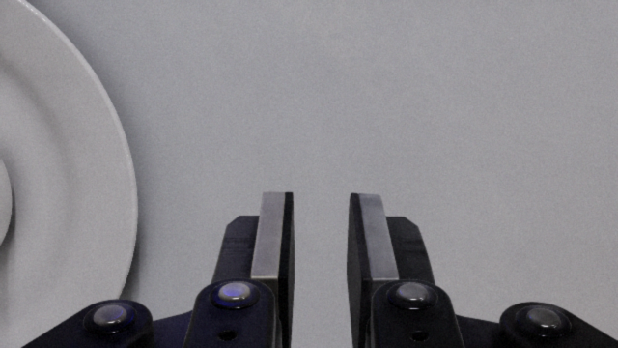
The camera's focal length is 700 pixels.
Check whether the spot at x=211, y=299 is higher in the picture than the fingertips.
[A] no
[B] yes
[A]
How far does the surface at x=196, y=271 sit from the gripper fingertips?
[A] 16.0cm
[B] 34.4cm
[A]
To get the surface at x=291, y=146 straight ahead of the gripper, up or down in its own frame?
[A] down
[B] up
[A]
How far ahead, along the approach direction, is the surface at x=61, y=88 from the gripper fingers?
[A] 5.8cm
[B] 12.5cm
[B]
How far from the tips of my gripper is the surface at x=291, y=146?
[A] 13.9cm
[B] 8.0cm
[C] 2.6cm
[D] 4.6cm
[A]
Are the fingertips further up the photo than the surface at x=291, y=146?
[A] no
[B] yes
[A]
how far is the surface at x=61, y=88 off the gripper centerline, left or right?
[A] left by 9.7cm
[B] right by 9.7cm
[A]
